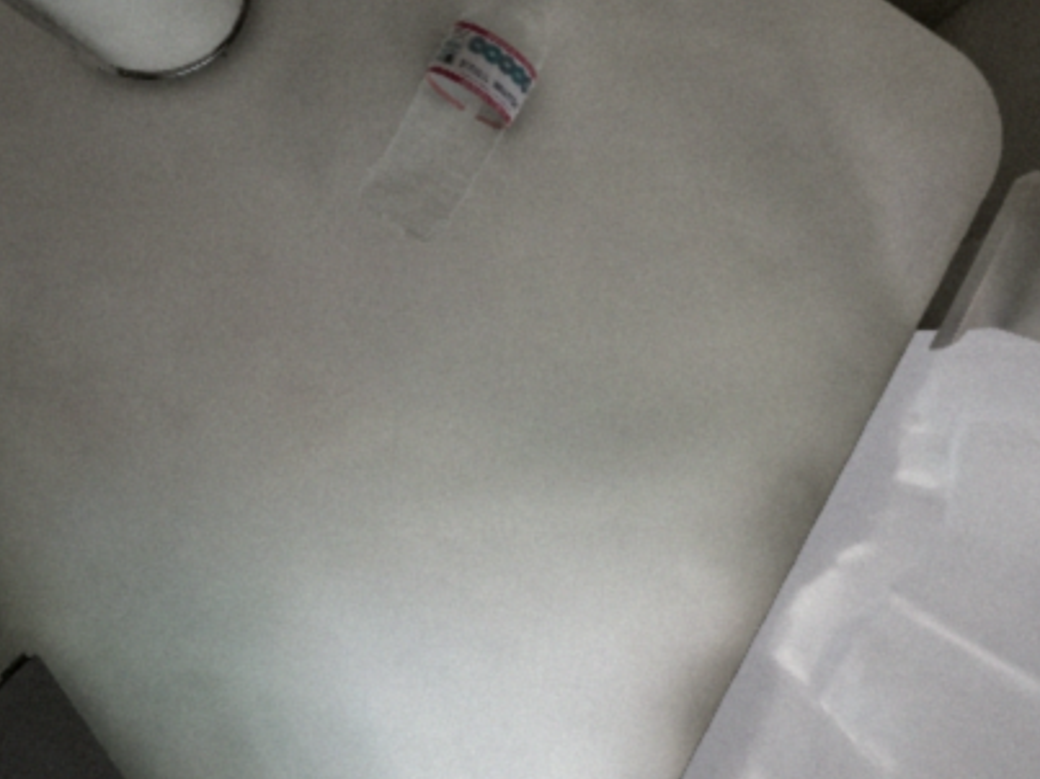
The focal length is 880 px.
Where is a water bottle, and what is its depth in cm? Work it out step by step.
Pixel: (398, 184)
Opposite edges: (425, 79), (507, 128)
Size in pixels = √((507 − 425)² + (128 − 79)²) = 96 px
True size ≈ 6.0 cm
Distance = focal length × true size ÷ size in pixels = 880 × 6.0 ÷ 96 = 55.0 cm
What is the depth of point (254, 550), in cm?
59.6
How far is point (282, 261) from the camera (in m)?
0.602
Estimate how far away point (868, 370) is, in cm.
67.7
